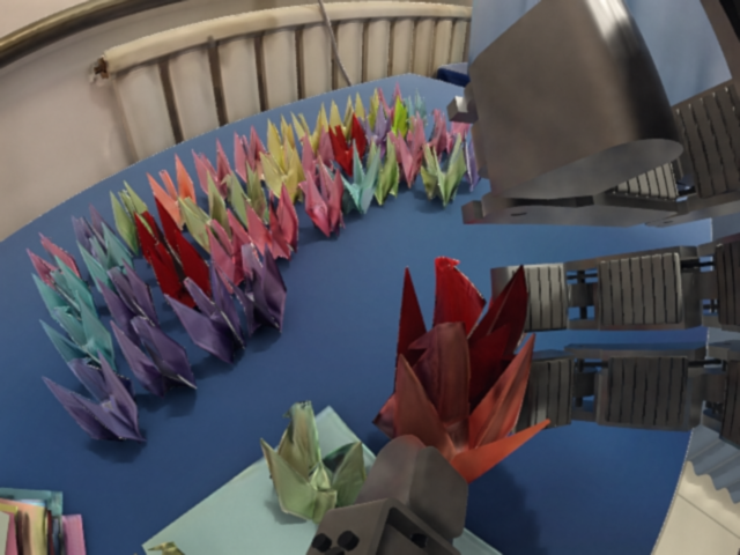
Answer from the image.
Measured from the camera, the point at (x=28, y=429) is 167 millimeters away.
The point at (x=211, y=523) and the point at (x=548, y=347) differ in depth, and the closer of them is the point at (x=211, y=523).
distance from the point at (x=28, y=429) to the point at (x=162, y=125) is roughly 460 millimeters
Measured point to point, the point at (x=104, y=264) and the point at (x=190, y=549) are 217 millimeters apart.
The camera is separated from the point at (x=162, y=125) by 464 millimeters.
The distance between the lens and the point at (x=275, y=174) is 316 millimeters.
In this image, the depth of the point at (x=104, y=264) is roughly 237 millimeters.
